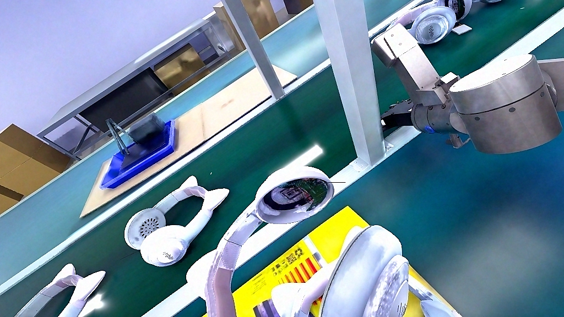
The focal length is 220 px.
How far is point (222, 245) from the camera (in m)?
0.263
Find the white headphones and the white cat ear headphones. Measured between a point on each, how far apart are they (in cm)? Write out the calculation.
White headphones: at (166, 249), depth ≈ 43.9 cm
White cat ear headphones: at (288, 196), depth ≈ 27.4 cm
Difference across the image ≈ 27.7 cm
Depth difference = 43.9 - 27.4 = 16.5 cm
Total distance = √(difference across the image² + depth difference²) = √(27.7² + 16.5²) = 32.2 cm
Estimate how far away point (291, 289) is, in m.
0.320
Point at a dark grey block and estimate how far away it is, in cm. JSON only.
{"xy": [150, 137], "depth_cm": 84.5}
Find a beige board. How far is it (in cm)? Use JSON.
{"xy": [189, 126], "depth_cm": 88.2}
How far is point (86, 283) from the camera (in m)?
0.516
